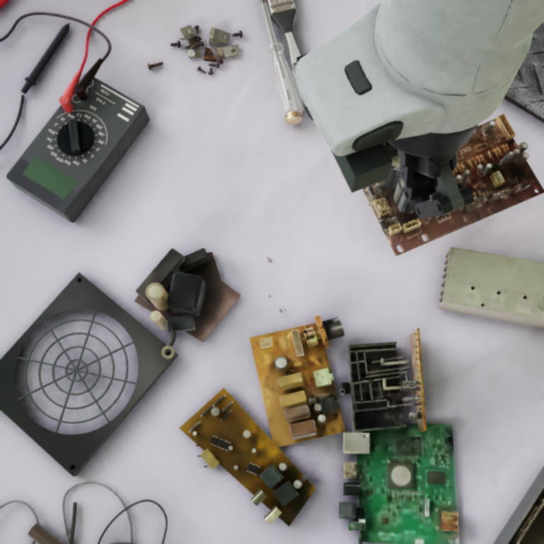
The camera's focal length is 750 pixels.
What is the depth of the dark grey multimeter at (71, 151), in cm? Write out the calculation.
Actual size ~ 13.4 cm
Opposite edges: (36, 200), (117, 90)
Size in pixels = sqrt((117 - 36)**2 + (200 - 90)**2) = 137 px
Distance from the camera = focal length * actual size / size in pixels = 750 * 13.4 / 137 = 73.4 cm
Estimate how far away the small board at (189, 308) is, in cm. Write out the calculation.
Actual size ~ 8.2 cm
Opposite edges: (159, 262), (208, 336)
Size in pixels = sqrt((208 - 159)**2 + (336 - 262)**2) = 89 px
Distance from the camera = focal length * actual size / size in pixels = 750 * 8.2 / 89 = 69.1 cm
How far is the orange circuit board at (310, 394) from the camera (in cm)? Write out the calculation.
Actual size ~ 10.1 cm
Opposite edges: (295, 327), (320, 437)
Size in pixels = sqrt((320 - 295)**2 + (437 - 327)**2) = 113 px
Distance from the camera = focal length * actual size / size in pixels = 750 * 10.1 / 113 = 67.0 cm
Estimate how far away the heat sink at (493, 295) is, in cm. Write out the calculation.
Actual size ~ 5.9 cm
Opposite edges: (490, 318), (501, 255)
Size in pixels = sqrt((501 - 490)**2 + (318 - 255)**2) = 64 px
Distance from the camera = focal length * actual size / size in pixels = 750 * 5.9 / 64 = 69.1 cm
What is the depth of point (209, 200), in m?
0.738
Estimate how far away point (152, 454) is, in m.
0.673
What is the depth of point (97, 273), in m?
0.723
